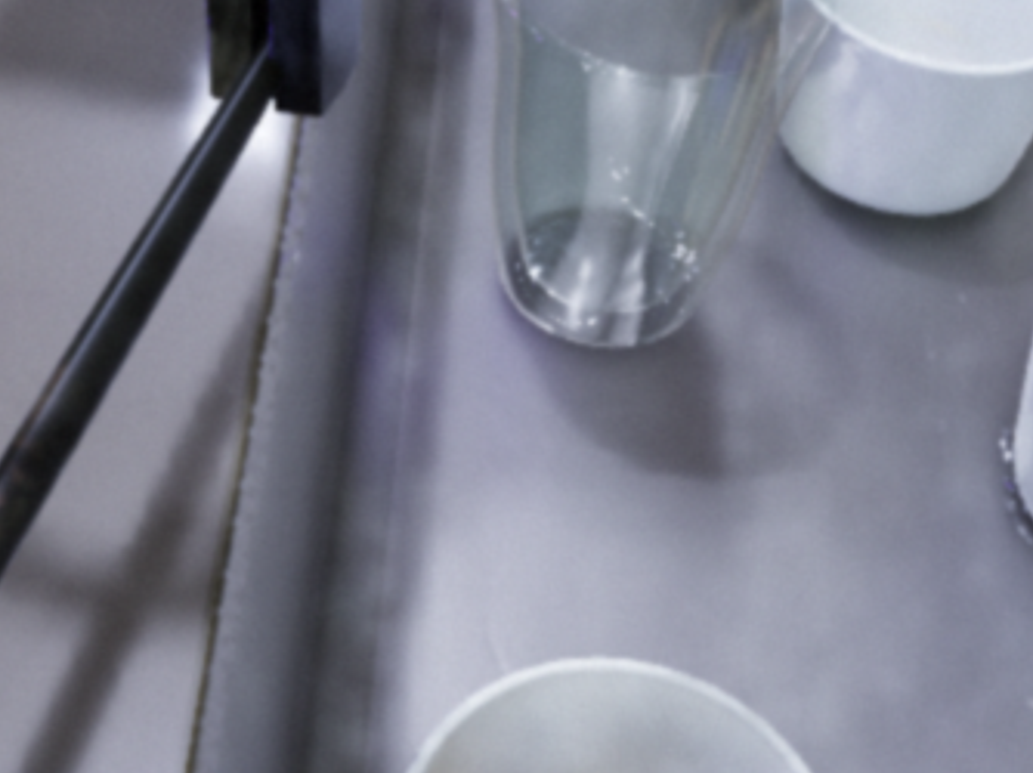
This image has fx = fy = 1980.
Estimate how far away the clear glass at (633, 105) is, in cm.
52.2
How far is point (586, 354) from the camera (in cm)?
56.1
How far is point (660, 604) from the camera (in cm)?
50.5
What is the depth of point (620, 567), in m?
0.511
